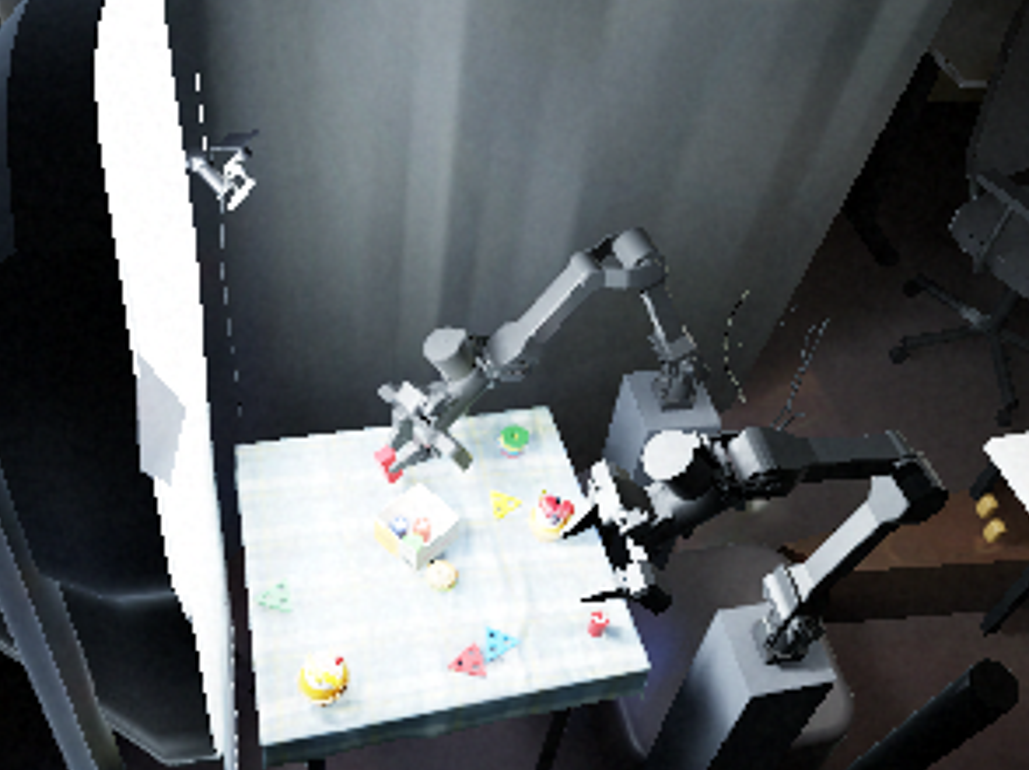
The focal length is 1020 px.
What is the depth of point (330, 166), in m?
1.694
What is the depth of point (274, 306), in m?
1.877
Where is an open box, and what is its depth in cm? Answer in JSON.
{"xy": [418, 509], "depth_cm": 154.9}
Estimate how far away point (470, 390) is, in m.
1.531
